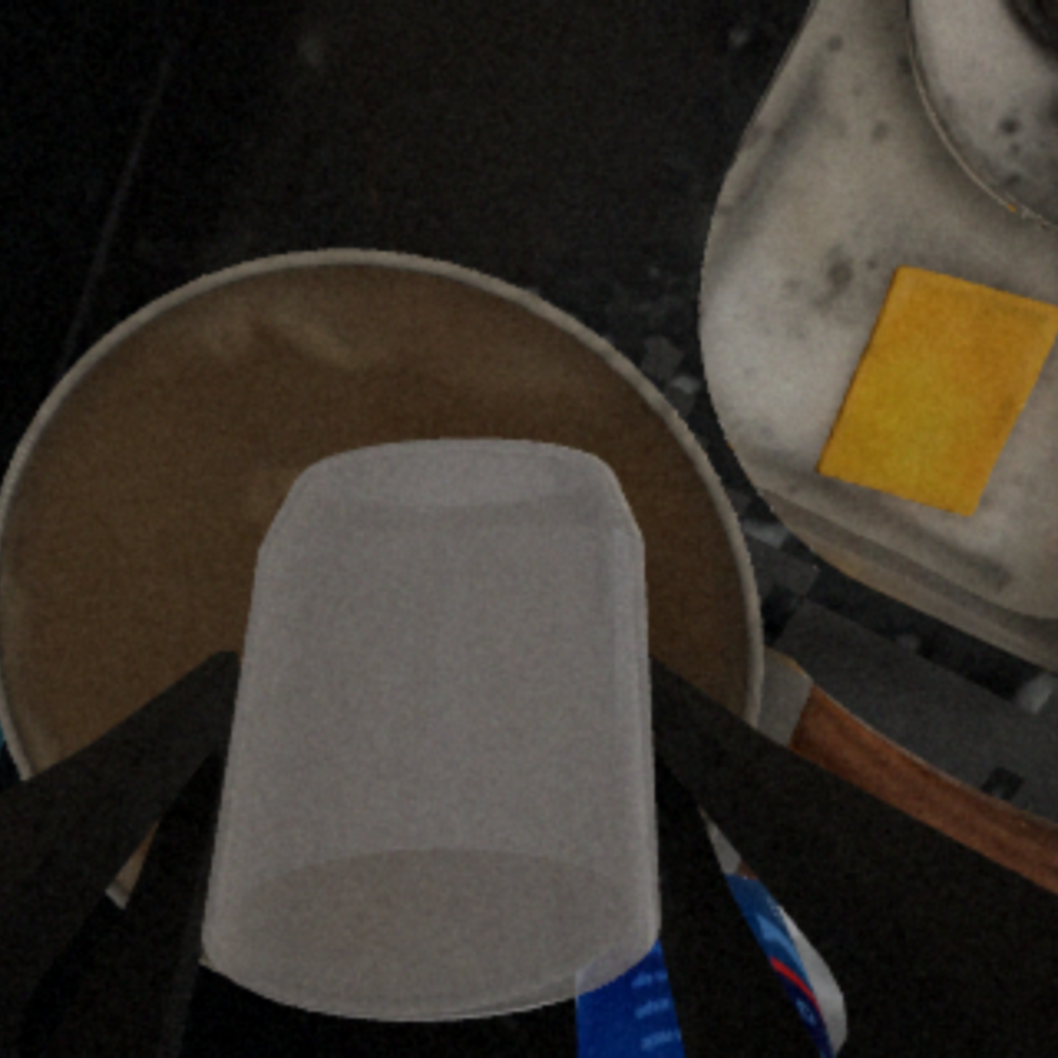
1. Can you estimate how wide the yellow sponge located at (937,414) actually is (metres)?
approximately 0.079 metres
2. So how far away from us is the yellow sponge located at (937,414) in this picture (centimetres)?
approximately 35.8 centimetres
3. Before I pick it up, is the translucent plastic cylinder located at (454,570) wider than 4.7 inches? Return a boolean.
false
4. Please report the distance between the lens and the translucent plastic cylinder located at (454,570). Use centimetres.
approximately 8.5 centimetres
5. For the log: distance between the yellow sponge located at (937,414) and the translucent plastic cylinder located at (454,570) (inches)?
approximately 14.4 inches
